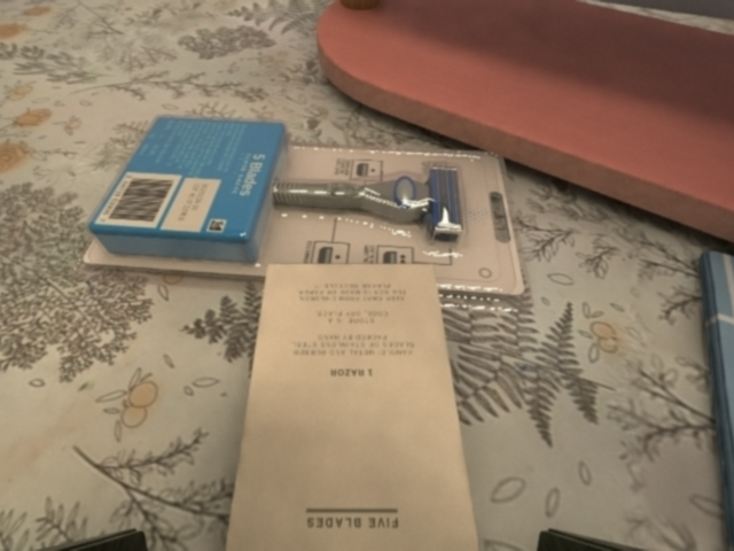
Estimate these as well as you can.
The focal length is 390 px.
Prompt: What's the distance to the spot at pixel [276, 377] from the camera position? Round it.
Response: Roughly 0.11 m.

Prompt: So how far away from us is the packaged shaving razor seen at [161, 223] in this picture? Round it.
Response: Roughly 0.15 m.

Prompt: How far from the camera would you say the spot at pixel [538, 349] is? Round it.
Response: Roughly 0.15 m.

